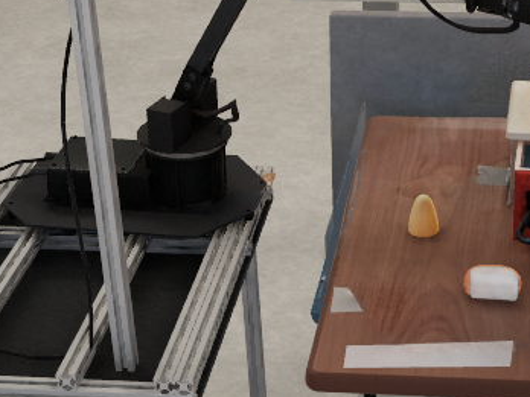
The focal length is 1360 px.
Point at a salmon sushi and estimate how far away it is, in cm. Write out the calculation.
Location: (498, 276)
Endpoints: (463, 280), (520, 283)
Size in the image = sqrt((520 - 463)^2 + (283 - 280)^2) = 57 px
Real size: about 6.0 cm
Depth = focal length * real size / size in the image = 1360 * 6.0 / 57 = 143.2 cm
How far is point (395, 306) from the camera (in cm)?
139.2
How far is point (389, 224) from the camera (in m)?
1.544
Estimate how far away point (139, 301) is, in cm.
145.0
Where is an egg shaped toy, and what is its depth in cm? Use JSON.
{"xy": [424, 212], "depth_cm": 150.7}
